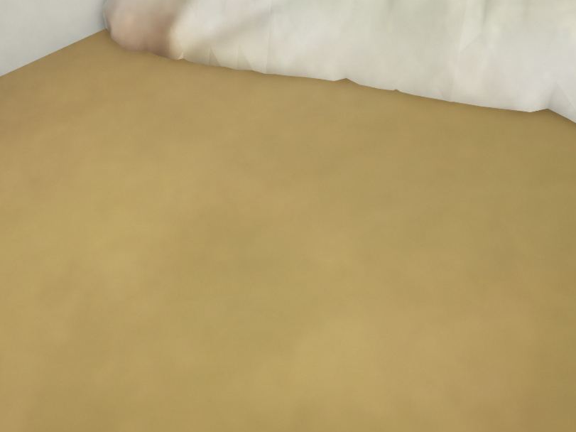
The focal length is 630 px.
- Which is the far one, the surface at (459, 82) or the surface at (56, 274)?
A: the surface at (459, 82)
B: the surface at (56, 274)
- A
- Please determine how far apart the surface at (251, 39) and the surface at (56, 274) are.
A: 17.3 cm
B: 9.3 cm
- B
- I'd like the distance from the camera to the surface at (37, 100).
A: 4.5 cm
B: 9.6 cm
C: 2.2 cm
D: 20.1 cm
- D
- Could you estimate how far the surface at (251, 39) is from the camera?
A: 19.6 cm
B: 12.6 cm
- A
